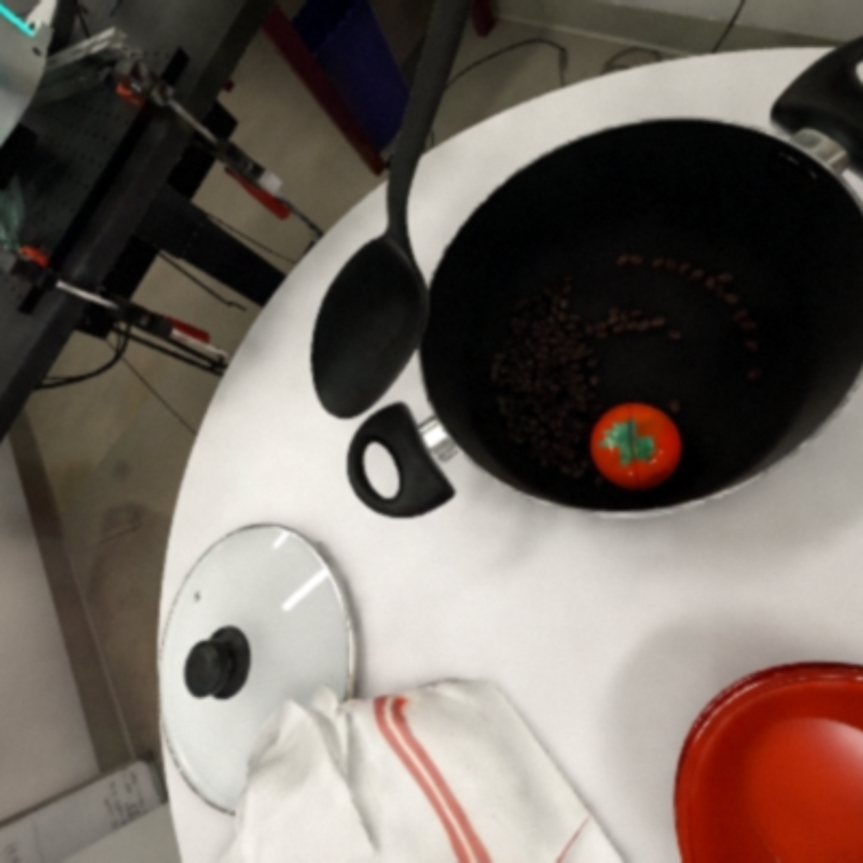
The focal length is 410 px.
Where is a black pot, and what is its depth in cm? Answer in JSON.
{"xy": [540, 231], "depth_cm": 33.2}
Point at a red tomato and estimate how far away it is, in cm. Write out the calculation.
Pixel: (646, 434)
Edge pixels: (604, 414), (666, 476)
Size in the image = sqrt((666 - 604)^2 + (476 - 414)^2) = 88 px
Physical size: about 5.6 cm
Distance from the camera = focal length * physical size / size in the image = 410 * 5.6 / 88 = 26.1 cm
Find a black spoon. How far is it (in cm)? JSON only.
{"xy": [350, 335], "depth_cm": 24.7}
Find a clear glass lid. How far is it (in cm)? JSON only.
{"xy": [236, 656], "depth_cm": 35.9}
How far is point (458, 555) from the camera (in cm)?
34.2
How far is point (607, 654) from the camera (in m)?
0.283
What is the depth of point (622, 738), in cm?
26.9
